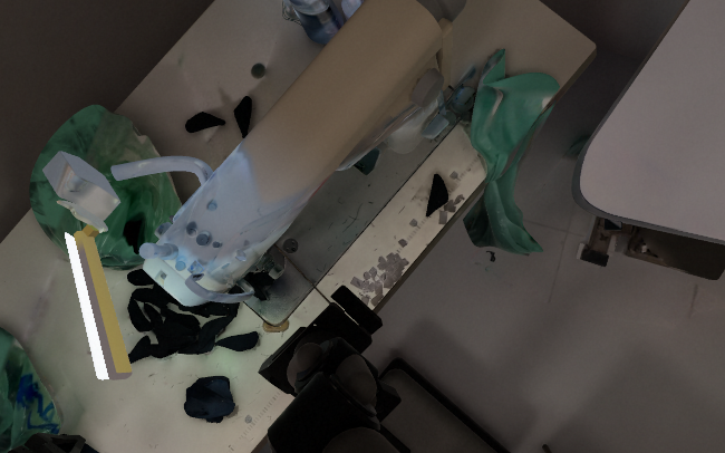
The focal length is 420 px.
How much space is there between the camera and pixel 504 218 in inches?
27.42

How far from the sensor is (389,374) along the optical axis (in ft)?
3.89

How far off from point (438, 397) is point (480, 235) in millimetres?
640

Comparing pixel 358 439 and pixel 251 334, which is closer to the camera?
pixel 358 439

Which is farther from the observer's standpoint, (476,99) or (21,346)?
(21,346)

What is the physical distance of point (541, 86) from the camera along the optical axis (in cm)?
62.6

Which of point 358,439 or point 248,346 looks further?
point 248,346

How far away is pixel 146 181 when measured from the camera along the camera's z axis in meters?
0.69

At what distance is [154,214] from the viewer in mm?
667

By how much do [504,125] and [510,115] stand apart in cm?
1.9

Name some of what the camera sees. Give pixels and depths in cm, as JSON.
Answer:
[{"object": "green plastic bag", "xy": [498, 122], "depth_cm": 61.8}]

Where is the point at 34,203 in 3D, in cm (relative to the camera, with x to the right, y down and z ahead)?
(-49.7, -3.5, 74.8)

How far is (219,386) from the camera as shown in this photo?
2.241ft

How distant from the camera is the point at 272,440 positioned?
0.973 feet

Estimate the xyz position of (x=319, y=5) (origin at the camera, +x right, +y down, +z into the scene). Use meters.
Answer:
(-0.055, -0.321, 0.628)

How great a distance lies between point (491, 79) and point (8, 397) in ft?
2.82

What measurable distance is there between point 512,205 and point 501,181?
0.172 feet

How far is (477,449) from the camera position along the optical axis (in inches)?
43.47
